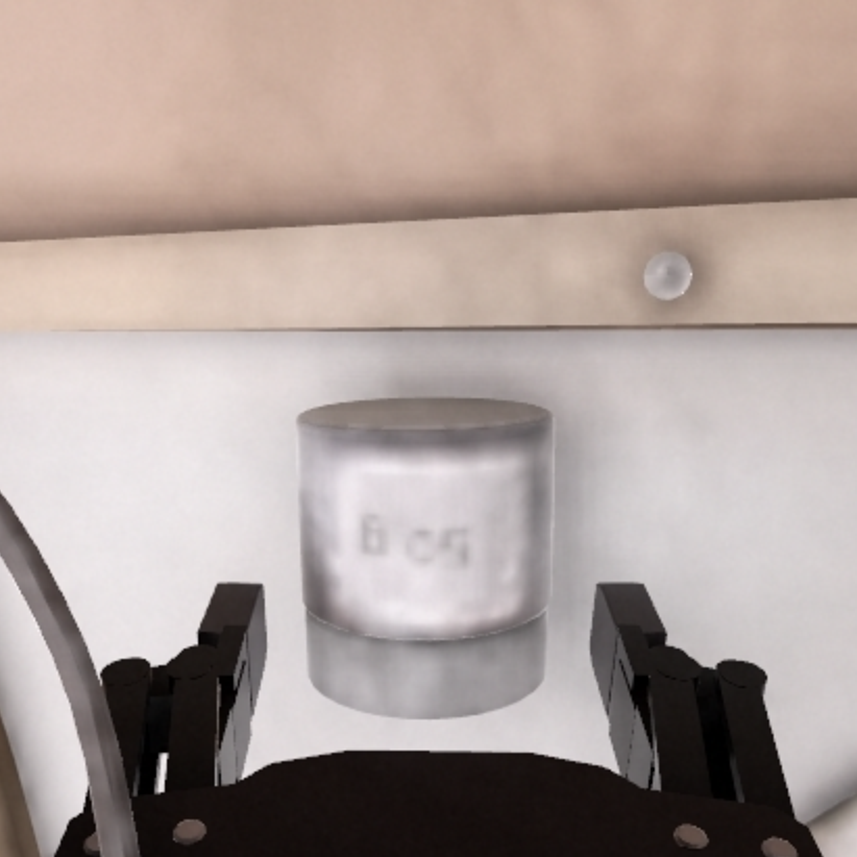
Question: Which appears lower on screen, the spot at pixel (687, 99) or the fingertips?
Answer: The fingertips

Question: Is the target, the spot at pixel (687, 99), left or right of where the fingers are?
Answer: Right

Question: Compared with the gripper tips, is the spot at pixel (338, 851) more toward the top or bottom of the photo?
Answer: Bottom

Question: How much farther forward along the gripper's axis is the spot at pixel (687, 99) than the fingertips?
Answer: 1.6 inches

